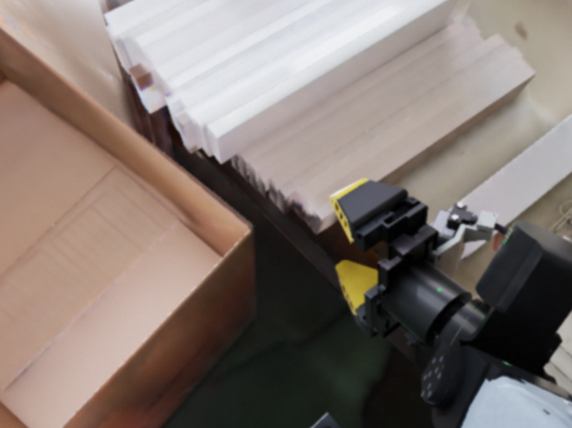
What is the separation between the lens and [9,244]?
32.73 inches

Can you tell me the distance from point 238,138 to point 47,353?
538 mm

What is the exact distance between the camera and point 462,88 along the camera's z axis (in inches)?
21.09

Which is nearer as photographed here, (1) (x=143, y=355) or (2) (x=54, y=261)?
(1) (x=143, y=355)

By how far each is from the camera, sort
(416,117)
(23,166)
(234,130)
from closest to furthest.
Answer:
(234,130) → (416,117) → (23,166)

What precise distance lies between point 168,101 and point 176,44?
0.060 metres

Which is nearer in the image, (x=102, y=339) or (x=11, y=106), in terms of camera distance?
(x=102, y=339)

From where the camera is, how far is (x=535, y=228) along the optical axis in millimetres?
345

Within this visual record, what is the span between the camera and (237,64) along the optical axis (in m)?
0.470

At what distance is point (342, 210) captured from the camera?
40.3cm

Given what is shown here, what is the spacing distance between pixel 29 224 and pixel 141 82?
0.508 metres

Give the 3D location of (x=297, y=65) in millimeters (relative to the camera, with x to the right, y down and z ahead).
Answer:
(11, -141, 470)

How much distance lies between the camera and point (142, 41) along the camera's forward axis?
469 millimetres

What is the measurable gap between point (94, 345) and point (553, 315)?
0.693m

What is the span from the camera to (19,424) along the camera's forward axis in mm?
718

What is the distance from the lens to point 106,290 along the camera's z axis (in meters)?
0.812

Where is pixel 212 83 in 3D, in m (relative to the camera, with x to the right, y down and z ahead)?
(-0.067, -0.119, 0.457)
